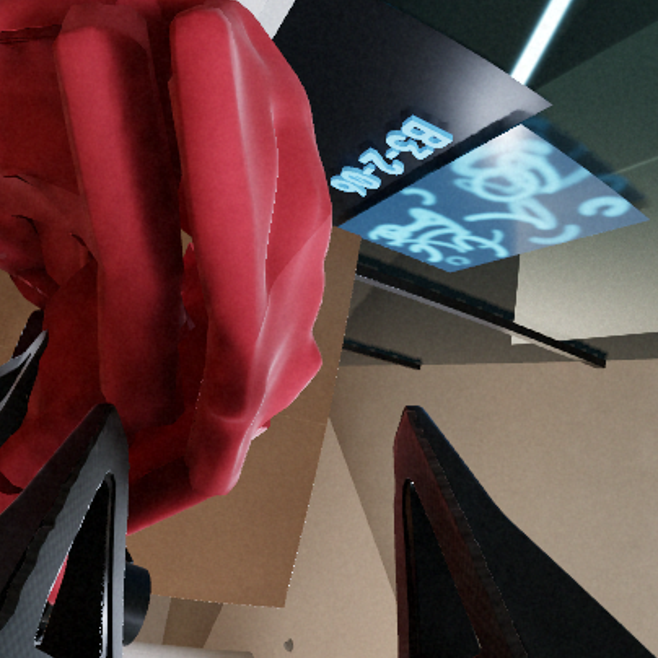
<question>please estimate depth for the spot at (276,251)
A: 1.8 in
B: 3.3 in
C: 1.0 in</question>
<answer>B</answer>
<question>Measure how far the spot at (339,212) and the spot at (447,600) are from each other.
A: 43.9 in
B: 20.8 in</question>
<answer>A</answer>
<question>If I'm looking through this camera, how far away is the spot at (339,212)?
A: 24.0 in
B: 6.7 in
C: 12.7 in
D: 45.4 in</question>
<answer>D</answer>
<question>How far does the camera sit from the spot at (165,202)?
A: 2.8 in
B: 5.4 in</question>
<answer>A</answer>
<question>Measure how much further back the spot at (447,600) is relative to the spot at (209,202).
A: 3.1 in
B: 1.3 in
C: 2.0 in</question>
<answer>B</answer>
